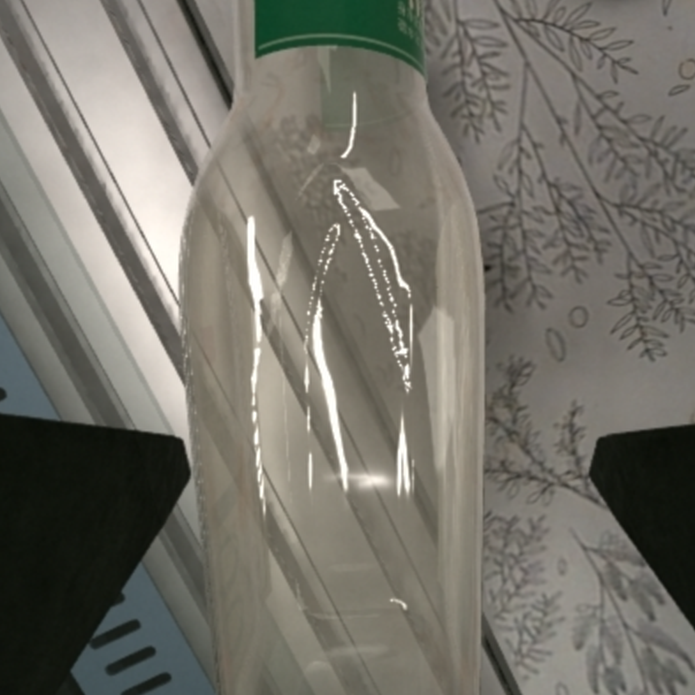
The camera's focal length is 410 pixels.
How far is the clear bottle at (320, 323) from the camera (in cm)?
6.8
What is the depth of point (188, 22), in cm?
12.0
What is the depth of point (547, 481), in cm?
13.7
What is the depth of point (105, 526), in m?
0.068
